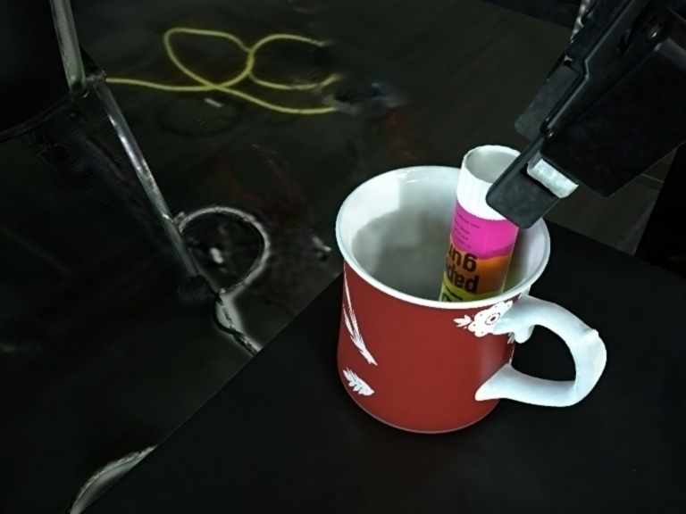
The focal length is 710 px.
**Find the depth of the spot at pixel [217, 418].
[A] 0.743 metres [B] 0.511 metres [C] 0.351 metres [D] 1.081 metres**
C

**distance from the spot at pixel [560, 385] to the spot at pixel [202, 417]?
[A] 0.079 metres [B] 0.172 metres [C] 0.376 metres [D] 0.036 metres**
B

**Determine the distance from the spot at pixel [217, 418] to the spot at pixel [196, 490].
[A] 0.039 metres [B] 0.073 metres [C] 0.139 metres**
A

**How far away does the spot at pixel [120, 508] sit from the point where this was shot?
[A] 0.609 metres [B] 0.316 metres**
B

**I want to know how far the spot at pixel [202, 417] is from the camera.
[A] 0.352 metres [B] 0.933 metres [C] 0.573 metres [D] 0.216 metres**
A

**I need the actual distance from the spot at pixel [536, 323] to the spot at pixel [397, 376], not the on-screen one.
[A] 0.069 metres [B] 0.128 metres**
A

